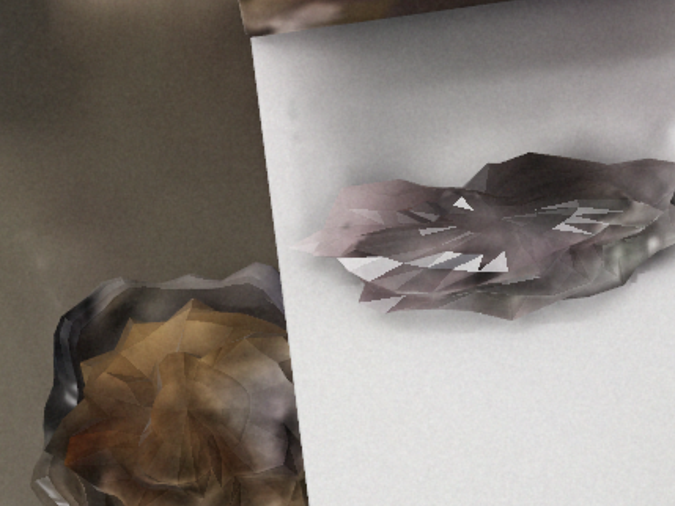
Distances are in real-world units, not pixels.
Distance (the spot at pixel (247, 168), the spot at pixel (494, 357)) - 3 feet
the spot at pixel (537, 143) range from camera - 3 feet
lens-to-spot at pixel (494, 357) distance - 3 feet
farther from viewpoint the spot at pixel (156, 472) vs the spot at pixel (365, 332) - the spot at pixel (156, 472)
dist the spot at pixel (537, 143) to the spot at pixel (77, 201) - 3 feet
the spot at pixel (106, 432) camera range - 4 feet
lens-to-spot at pixel (247, 168) distance - 5 feet
